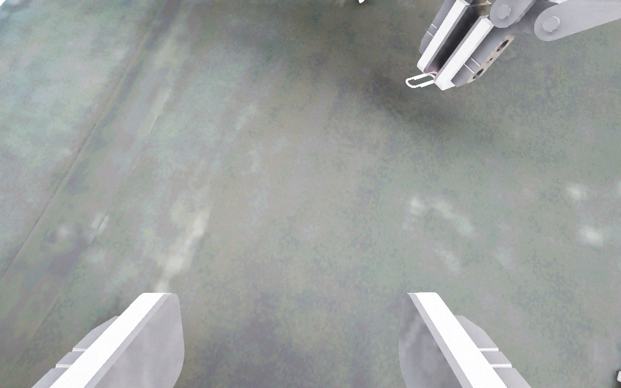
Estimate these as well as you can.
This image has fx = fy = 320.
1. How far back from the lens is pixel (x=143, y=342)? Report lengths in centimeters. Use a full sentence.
The range from the camera to pixel (x=143, y=342) is 6.1cm.
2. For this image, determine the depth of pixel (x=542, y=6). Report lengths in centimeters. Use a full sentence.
Looking through the camera, pixel (x=542, y=6) is about 12.6cm away.
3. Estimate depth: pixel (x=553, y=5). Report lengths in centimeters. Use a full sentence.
Pixel (x=553, y=5) sits 12.3cm from the camera.
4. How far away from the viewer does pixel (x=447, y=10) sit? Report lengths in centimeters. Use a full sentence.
Pixel (x=447, y=10) lies at roughly 15.4cm from the camera.
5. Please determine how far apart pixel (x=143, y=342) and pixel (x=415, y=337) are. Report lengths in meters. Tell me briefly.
Straight-line distance, pixel (x=143, y=342) to pixel (x=415, y=337): 0.055m.
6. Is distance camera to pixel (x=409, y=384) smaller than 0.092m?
Yes.
